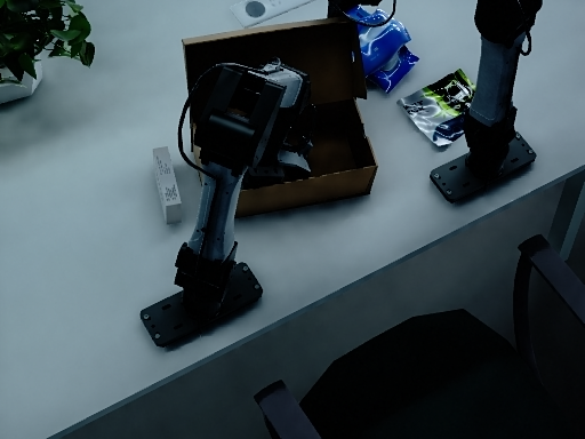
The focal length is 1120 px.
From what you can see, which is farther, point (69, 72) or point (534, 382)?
point (534, 382)

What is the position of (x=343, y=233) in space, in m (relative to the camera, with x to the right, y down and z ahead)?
(0.089, 0.025, 1.945)

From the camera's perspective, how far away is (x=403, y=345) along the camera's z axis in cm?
221.8

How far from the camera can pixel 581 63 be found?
86.10 inches

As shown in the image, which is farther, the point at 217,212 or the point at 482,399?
the point at 482,399

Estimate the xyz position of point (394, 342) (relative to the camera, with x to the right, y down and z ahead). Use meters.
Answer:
(0.204, 0.245, 2.225)

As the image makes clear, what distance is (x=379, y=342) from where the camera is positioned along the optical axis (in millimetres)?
2231

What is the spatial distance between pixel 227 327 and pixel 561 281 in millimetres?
660

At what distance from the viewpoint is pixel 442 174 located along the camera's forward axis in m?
1.999

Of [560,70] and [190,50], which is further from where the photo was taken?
[560,70]

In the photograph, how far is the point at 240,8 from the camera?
2184 mm

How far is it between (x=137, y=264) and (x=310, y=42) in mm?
481

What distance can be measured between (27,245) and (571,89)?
1062 millimetres

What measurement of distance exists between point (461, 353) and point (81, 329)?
791 mm

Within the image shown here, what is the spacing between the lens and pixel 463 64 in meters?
2.161

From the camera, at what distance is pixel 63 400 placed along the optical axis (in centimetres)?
174.9

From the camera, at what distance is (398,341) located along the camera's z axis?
2.226 meters
